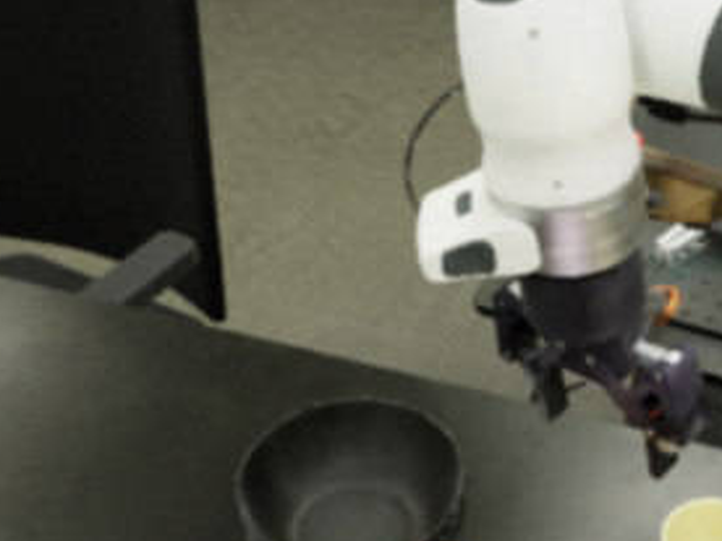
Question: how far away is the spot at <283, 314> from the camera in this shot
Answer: 8.0 ft

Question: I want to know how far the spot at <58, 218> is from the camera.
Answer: 6.1 ft

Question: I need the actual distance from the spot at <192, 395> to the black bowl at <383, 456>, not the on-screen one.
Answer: 0.8 ft

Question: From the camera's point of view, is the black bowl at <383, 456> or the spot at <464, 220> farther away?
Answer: the black bowl at <383, 456>

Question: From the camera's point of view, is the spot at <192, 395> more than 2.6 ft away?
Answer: yep

